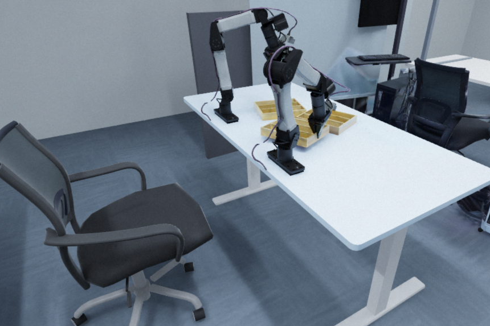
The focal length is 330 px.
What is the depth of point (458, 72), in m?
1.971
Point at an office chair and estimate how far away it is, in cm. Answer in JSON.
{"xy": [442, 101], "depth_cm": 220.3}
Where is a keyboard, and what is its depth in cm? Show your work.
Position in the image: (372, 58)
Endpoints: (358, 58), (406, 56)
Size in the image = √((406 - 358)² + (58 - 56)²) = 48 px
Actual size ≈ 43.9 cm
Depth = focal length × actual size / size in the image = 330 × 43.9 / 48 = 301.8 cm
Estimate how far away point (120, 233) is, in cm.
114.1
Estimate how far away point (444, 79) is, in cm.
210.1
